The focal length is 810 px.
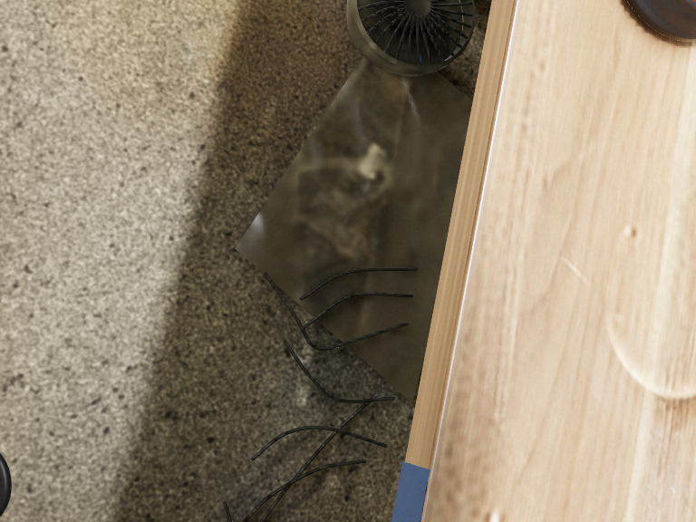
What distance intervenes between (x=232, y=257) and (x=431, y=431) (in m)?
0.878

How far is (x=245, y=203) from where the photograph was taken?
121.5cm

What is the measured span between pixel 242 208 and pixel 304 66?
0.827 feet

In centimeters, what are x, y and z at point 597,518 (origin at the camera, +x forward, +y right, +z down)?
(37.5, 11.6, 11.9)

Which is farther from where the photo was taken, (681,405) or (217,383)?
(217,383)

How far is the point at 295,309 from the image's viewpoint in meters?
1.233

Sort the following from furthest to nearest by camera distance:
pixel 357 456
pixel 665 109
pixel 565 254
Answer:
pixel 357 456
pixel 665 109
pixel 565 254

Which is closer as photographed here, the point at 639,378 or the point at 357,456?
the point at 639,378

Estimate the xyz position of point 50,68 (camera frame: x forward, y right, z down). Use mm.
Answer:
(1118, -411, -266)

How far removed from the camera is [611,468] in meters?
0.381

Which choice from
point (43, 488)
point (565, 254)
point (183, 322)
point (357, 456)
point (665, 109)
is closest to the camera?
point (565, 254)

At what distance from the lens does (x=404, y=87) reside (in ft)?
4.396

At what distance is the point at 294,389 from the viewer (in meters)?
1.221

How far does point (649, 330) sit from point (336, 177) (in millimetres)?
909

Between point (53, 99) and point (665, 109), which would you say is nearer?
point (665, 109)

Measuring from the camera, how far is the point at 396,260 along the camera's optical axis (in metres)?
1.302

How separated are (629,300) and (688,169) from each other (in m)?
0.081

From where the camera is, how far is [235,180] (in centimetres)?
121.2

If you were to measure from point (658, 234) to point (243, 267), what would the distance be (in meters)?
0.859

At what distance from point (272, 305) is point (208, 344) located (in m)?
0.112

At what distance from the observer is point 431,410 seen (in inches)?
13.96

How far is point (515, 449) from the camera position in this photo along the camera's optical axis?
1.182 feet

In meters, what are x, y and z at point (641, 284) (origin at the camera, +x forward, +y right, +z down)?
(0.398, 0.144, 0.011)
